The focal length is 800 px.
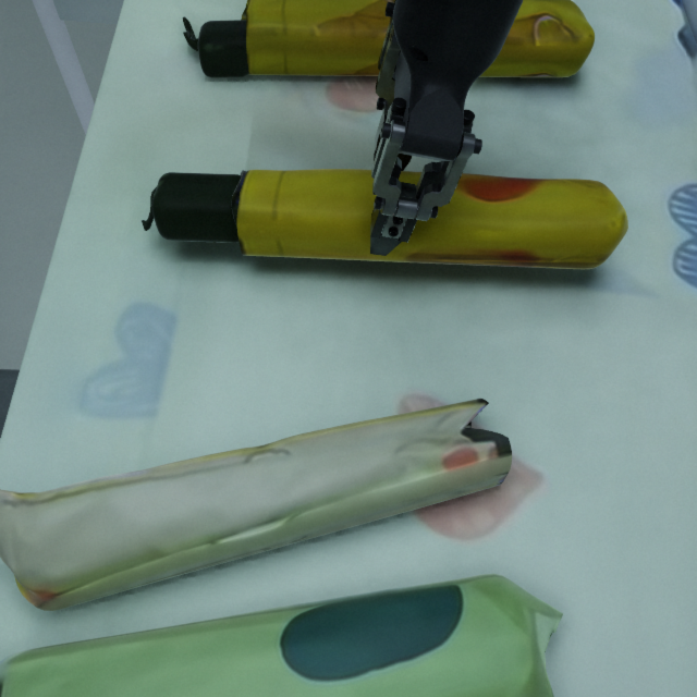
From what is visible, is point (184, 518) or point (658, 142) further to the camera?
point (658, 142)

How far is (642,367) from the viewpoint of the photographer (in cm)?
45.7

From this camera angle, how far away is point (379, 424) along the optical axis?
38.8cm

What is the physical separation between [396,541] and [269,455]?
8.4cm

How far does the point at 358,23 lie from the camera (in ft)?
1.744

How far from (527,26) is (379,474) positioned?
1.080 ft

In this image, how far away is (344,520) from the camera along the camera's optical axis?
38.7 centimetres

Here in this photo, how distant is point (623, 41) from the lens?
1.918 feet

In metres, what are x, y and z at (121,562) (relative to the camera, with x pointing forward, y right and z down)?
(0.361, -0.103, 0.097)

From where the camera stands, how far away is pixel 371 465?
14.89 inches

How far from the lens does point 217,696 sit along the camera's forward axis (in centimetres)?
33.3

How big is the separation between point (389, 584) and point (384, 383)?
11.1cm

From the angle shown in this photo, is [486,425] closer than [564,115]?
Yes

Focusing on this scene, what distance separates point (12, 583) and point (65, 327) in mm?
147

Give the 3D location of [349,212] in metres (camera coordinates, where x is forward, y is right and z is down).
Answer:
(0.428, 0.000, -0.073)

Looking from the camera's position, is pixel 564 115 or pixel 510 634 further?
pixel 564 115

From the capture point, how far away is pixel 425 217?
381 mm
